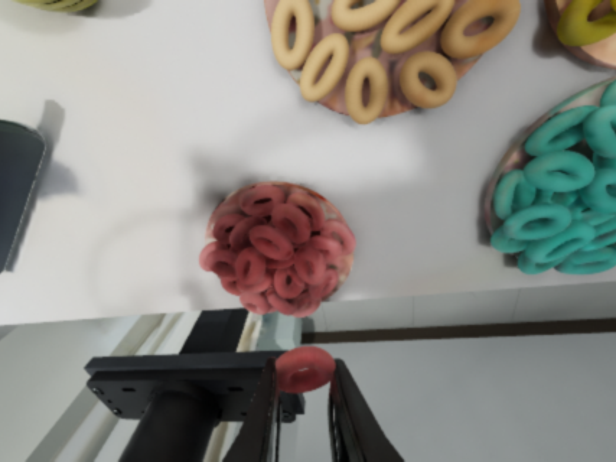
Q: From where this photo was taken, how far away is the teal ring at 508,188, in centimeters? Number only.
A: 13.4
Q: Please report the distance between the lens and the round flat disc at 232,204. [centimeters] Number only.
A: 15.3
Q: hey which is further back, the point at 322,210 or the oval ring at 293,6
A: point at 322,210
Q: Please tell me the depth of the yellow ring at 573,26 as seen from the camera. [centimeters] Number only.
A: 10.3
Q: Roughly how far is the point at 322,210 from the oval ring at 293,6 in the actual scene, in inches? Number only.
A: 3.6
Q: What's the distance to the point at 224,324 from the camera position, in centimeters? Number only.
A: 28.3
